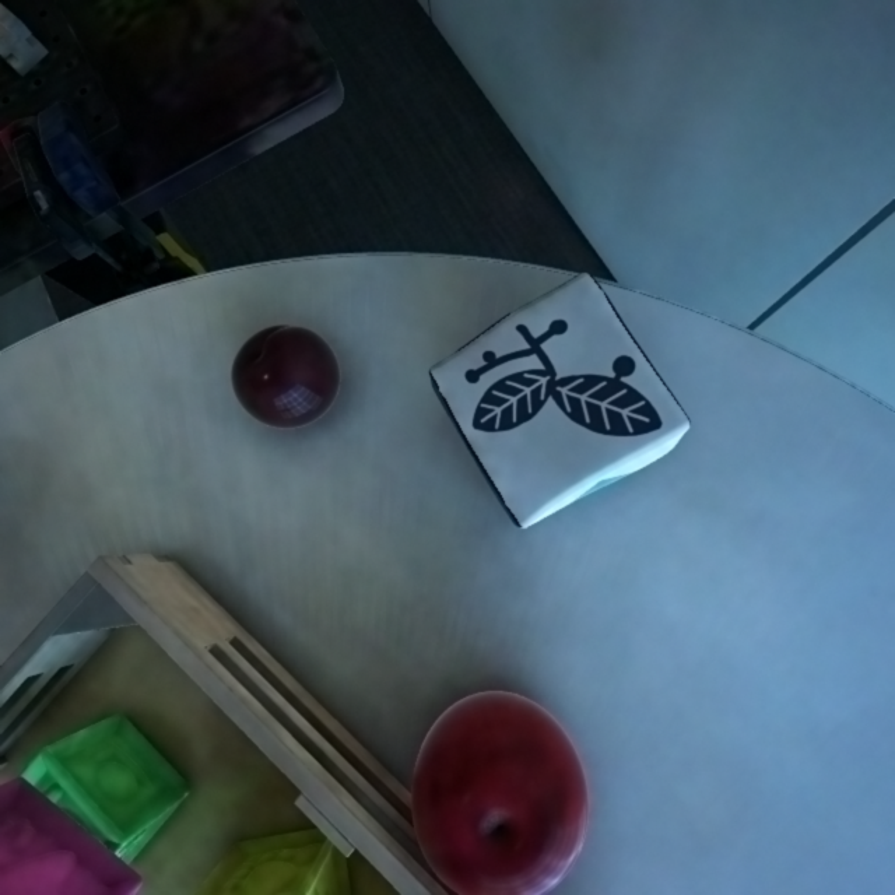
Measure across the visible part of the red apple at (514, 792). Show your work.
Physical size ~ 7.0 cm
Edge pixels: (411, 792), (588, 792)
Size in pixels = 588 - 411 = 177 px
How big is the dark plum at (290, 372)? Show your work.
Physical size ~ 5.3 cm
Edge pixels: (249, 414), (324, 339)
Size in pixels = sqrt((324 - 249)**2 + (414 - 339)**2) = 106 px
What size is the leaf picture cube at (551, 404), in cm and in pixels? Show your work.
Physical size ~ 7.8 cm
Edge pixels: (471, 454), (643, 349)
Size in pixels = sqrt((643 - 471)**2 + (454 - 349)**2) = 202 px
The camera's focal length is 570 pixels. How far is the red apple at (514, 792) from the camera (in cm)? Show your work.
Distance from the camera = focal length * physical size / size in pixels = 570 * 7.0 / 177 = 22.5 cm
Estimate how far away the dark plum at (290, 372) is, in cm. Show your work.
Distance from the camera = focal length * physical size / size in pixels = 570 * 5.3 / 106 = 28.5 cm
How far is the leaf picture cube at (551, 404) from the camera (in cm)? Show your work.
Distance from the camera = focal length * physical size / size in pixels = 570 * 7.8 / 202 = 22.0 cm
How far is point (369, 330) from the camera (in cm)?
32.3
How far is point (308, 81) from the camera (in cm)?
40.0
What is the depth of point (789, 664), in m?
0.278
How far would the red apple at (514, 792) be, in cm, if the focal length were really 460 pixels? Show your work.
Distance from the camera = focal length * physical size / size in pixels = 460 * 7.0 / 177 = 18.2 cm
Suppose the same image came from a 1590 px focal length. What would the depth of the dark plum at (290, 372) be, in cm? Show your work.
Distance from the camera = focal length * physical size / size in pixels = 1590 * 5.3 / 106 = 79.5 cm
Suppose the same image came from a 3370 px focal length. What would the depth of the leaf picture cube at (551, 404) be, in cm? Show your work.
Distance from the camera = focal length * physical size / size in pixels = 3370 * 7.8 / 202 = 130.1 cm
